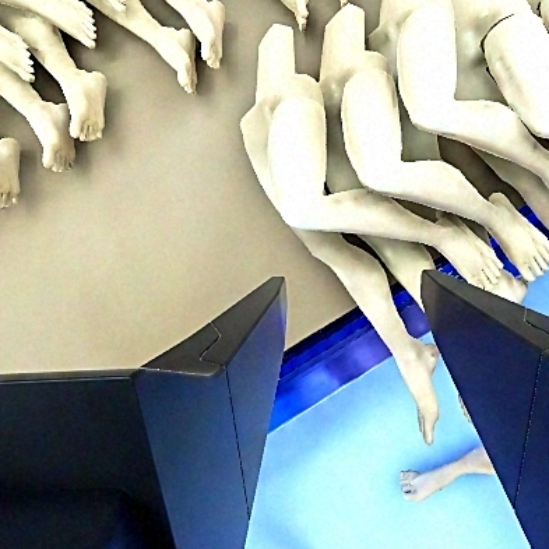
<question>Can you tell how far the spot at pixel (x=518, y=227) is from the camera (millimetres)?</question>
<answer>Roughly 145 millimetres from the viewpoint.</answer>
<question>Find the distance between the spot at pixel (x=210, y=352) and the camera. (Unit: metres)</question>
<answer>About 0.067 metres from the camera.</answer>
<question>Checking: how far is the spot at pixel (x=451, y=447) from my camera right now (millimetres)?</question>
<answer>Depth: 279 millimetres.</answer>
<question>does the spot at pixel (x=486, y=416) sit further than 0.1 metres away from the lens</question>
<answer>no</answer>
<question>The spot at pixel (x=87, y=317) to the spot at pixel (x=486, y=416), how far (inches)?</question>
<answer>I'd say 7.7 inches.</answer>
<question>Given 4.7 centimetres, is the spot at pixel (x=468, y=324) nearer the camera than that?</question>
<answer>no</answer>
